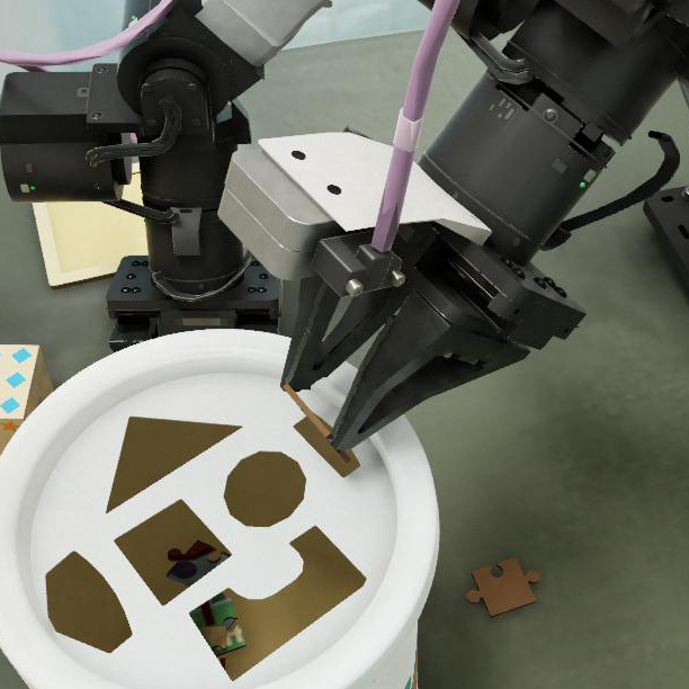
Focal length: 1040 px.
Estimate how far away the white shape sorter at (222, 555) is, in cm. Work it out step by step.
Physical span ≈ 18.0 cm
Endpoints: (24, 420), (386, 666)
Span in the image = √((386 − 24)² + (666 − 420)²) = 438 px
Distance = focal length × physical span / span in the image = 1040 × 18.0 / 438 = 42.7 cm
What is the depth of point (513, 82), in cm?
35.3
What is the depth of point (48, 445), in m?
0.427
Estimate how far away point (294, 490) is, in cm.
56.9
